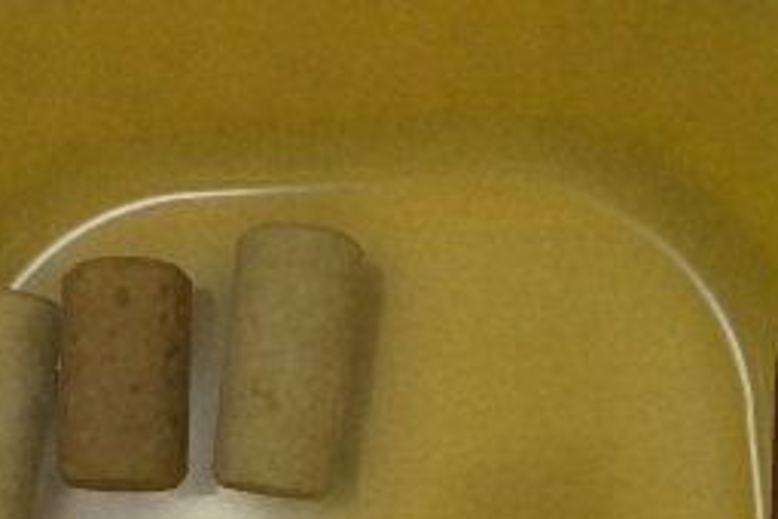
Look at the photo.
The span of the light beige cork near (294, 431) along its longest direction is 1.6 inches.
The span of the brown cork near (138, 413) from edge to edge is 0.8 inches.
The length of the brown cork near (138, 413) is about 1.4 inches.
A gripper closing on the light beige cork near (294, 431) needs an opening of about 0.8 inches.
A straight line from the light beige cork near (294, 431) to the brown cork near (138, 413) would be 0.9 inches long.
